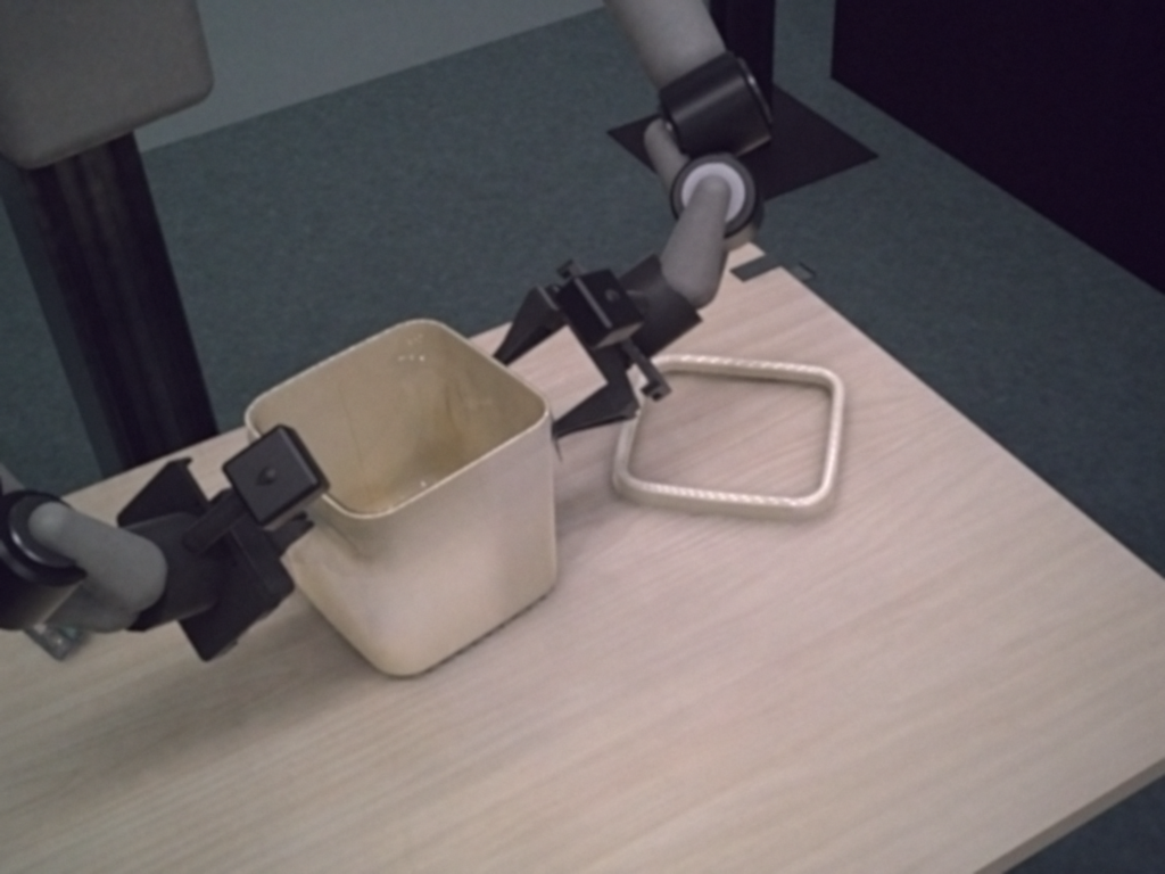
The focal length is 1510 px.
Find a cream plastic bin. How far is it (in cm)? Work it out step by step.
Location: (517, 551)
Edges: (334, 625), (554, 552)
Apparent size = √((554 − 334)² + (625 − 552)²) = 232 px
True size ≈ 15.3 cm
Depth = focal length × true size / apparent size = 1510 × 15.3 / 232 = 99.6 cm
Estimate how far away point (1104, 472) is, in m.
1.962
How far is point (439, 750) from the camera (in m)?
0.933
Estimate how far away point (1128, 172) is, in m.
2.201
